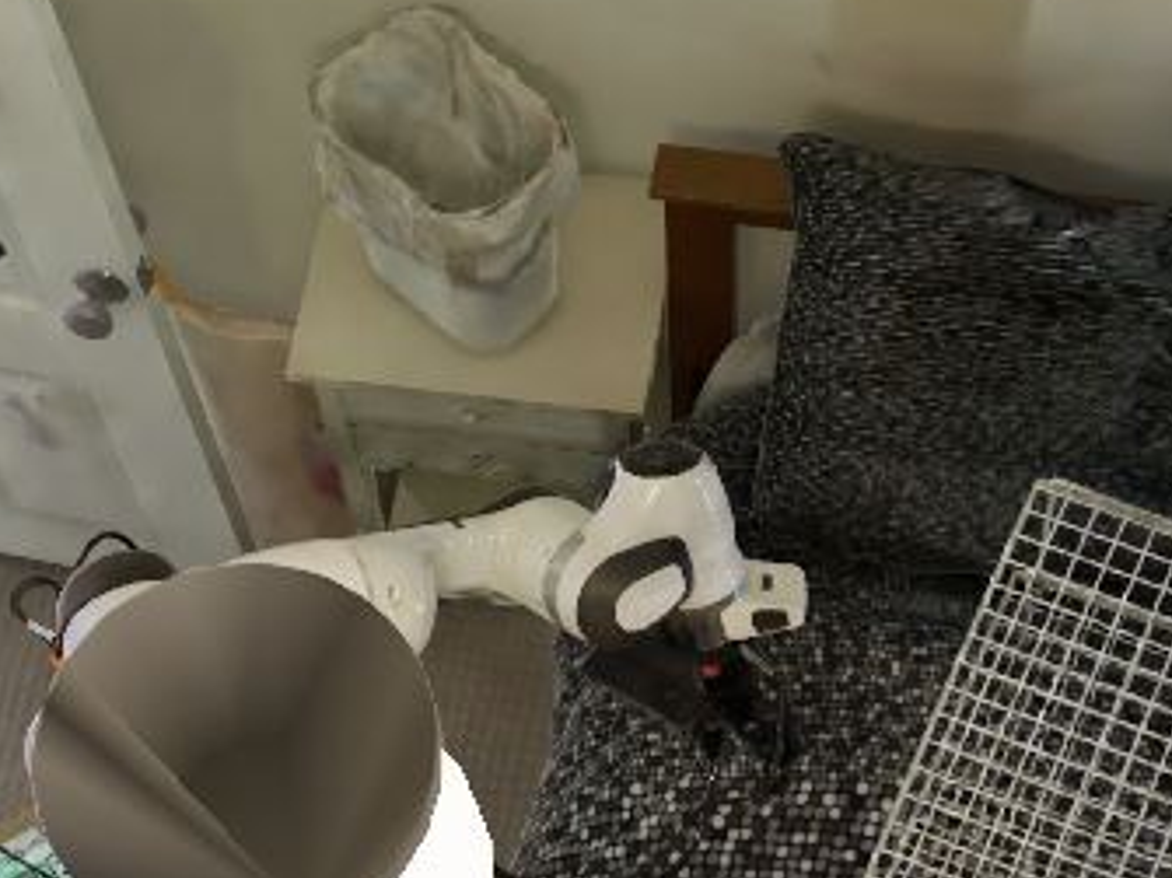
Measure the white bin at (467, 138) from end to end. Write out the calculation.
Actual span ≈ 33.3 cm
Edges: (325, 63), (555, 273)
Span in the image = √((555 − 325)² + (273 − 63)²) = 311 px
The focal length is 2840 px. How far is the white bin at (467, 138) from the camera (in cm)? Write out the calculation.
Depth = focal length × actual span ÷ span in the image = 2840 × 33.3 ÷ 311 = 304.1 cm
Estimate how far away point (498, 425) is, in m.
3.195
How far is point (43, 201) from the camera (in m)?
2.901
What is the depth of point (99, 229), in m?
2.925
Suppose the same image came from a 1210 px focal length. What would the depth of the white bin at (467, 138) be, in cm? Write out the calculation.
Depth = focal length × actual span ÷ span in the image = 1210 × 33.3 ÷ 311 = 129.6 cm
